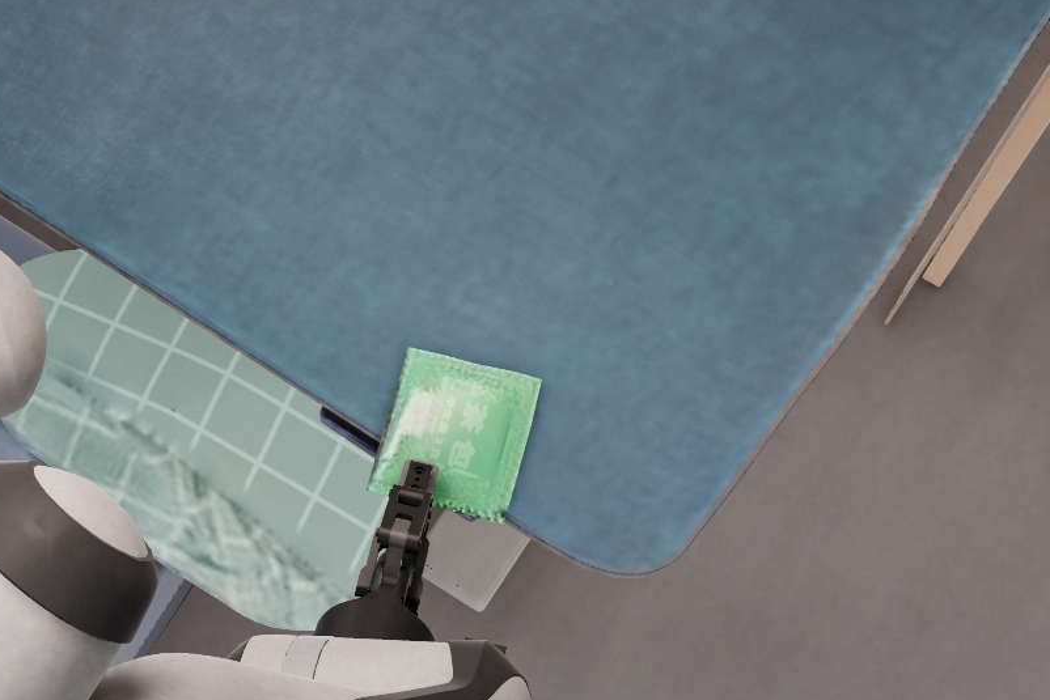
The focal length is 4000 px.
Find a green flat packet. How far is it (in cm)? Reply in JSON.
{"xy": [487, 403], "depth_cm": 249.5}
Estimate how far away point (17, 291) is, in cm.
213.2
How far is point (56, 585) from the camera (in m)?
1.82
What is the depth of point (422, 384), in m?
2.50
